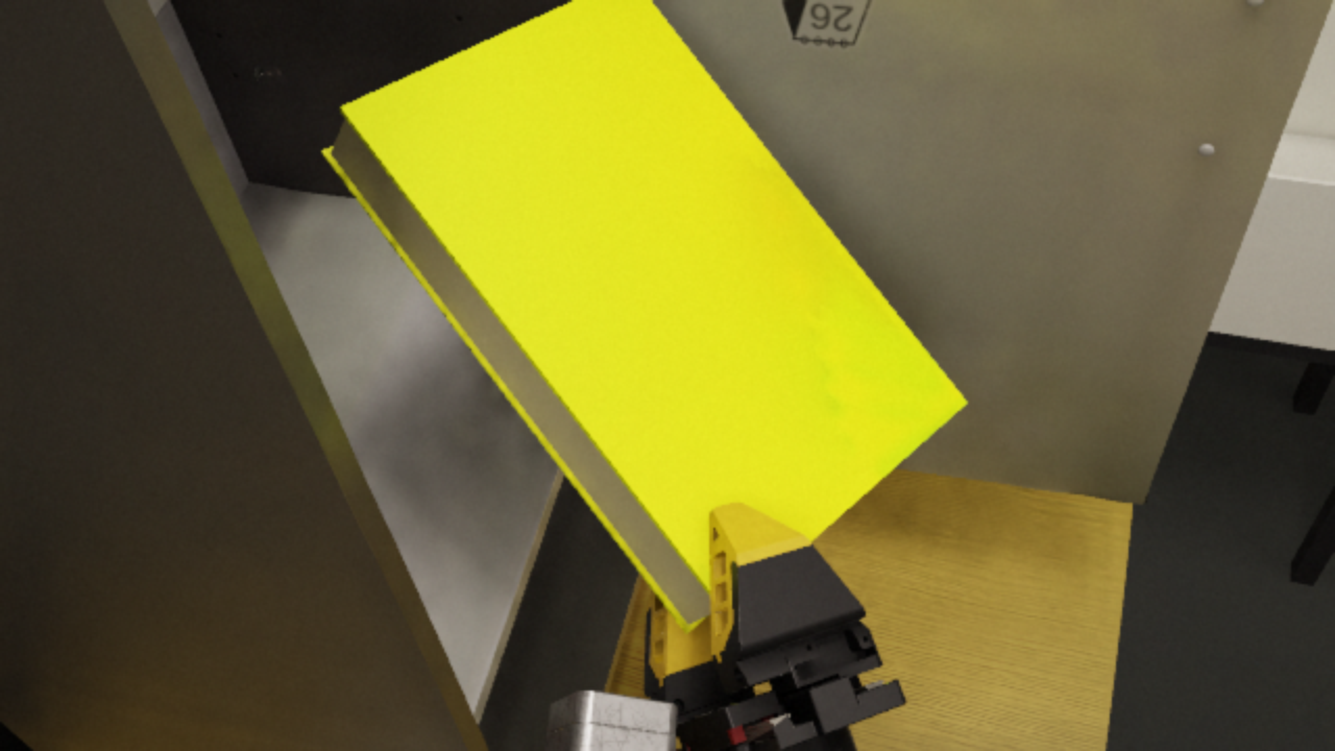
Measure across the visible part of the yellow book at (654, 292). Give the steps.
Actual span ≈ 26.3 cm
Endpoints: (469, 48), (830, 523)
Apparent span = √((830 − 469)² + (523 − 48)²) = 597 px
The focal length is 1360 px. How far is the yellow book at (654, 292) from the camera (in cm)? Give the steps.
Distance = focal length × actual span / apparent span = 1360 × 26.3 / 597 = 59.9 cm
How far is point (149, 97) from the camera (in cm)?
33.2
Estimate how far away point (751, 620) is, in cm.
52.2
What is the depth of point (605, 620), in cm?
95.1
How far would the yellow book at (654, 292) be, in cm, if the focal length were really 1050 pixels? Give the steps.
Distance = focal length × actual span / apparent span = 1050 × 26.3 / 597 = 46.3 cm
